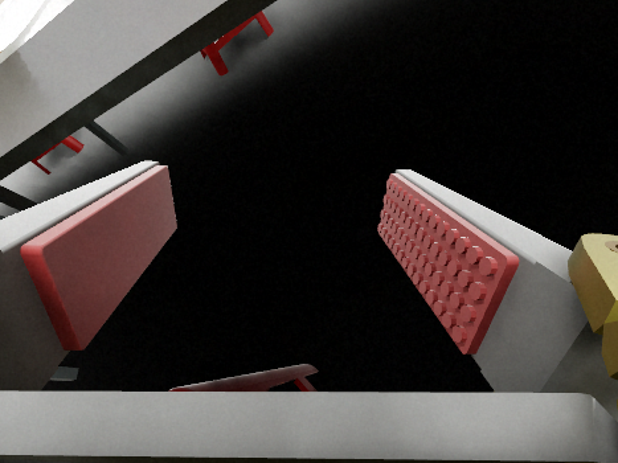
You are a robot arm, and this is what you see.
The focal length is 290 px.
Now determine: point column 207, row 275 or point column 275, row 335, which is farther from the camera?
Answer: Point column 207, row 275
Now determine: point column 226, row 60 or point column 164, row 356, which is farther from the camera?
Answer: Point column 226, row 60
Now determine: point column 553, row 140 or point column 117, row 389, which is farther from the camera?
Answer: Point column 117, row 389
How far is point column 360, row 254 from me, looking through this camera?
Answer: 32.9 in
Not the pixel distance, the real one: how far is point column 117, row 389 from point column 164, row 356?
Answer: 8.5 in
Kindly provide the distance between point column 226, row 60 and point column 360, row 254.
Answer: 59.5 in
